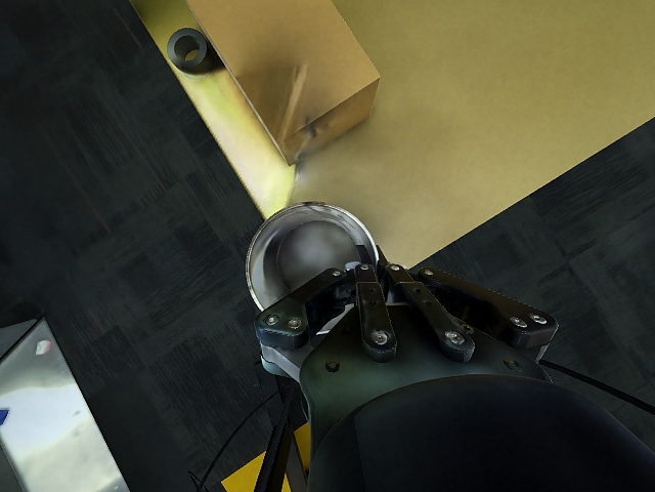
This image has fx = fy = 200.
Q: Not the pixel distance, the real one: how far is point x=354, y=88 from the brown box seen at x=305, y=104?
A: ~52 mm
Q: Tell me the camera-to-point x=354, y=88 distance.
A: Approximately 208 mm.
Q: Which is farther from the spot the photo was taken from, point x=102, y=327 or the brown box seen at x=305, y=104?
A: My answer is point x=102, y=327.
